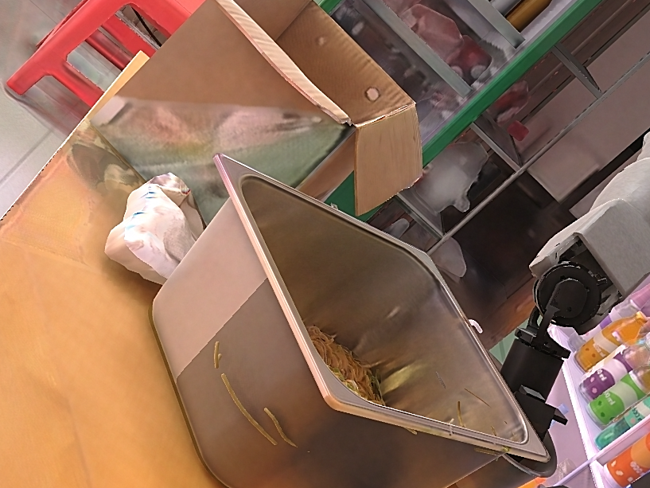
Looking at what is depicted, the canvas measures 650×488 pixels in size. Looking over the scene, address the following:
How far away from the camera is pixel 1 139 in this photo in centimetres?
242.8

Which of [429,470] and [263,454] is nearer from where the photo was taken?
[263,454]

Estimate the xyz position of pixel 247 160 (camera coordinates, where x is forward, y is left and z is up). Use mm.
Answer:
(1029, 78, 85)

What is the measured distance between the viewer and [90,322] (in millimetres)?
820

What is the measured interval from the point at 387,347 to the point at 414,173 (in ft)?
0.943

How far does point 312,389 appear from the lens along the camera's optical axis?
73.2 cm

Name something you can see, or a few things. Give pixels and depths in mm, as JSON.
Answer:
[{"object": "stainless steel pan", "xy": [266, 294], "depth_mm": 776}, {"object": "green drink bottle", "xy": [606, 408], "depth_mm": 2418}, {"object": "red plastic stool", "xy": [169, 8], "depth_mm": 2575}]

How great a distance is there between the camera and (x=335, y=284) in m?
1.023

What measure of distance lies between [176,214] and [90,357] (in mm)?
193

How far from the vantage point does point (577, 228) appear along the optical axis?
110.5 centimetres

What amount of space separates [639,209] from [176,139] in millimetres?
540

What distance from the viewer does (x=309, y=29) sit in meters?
1.298

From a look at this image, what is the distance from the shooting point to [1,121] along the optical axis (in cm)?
248.6

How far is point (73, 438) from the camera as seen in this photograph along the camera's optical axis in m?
0.711

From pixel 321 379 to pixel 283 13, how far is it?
667 mm

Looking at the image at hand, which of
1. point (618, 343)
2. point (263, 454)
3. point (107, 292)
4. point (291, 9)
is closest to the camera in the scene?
point (263, 454)

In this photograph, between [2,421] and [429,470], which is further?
[429,470]

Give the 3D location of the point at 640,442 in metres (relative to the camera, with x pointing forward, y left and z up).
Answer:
(2.178, -0.677, -0.426)
